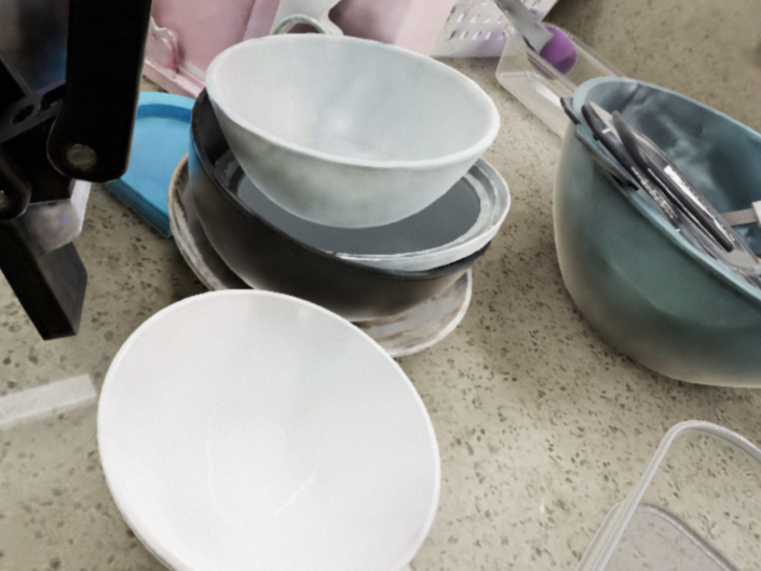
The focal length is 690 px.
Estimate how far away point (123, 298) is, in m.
0.337
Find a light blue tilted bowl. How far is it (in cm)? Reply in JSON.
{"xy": [399, 140], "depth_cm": 40.8}
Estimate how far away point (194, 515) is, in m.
0.265
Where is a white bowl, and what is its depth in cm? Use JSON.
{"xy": [236, 398], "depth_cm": 29.7}
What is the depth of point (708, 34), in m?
0.653
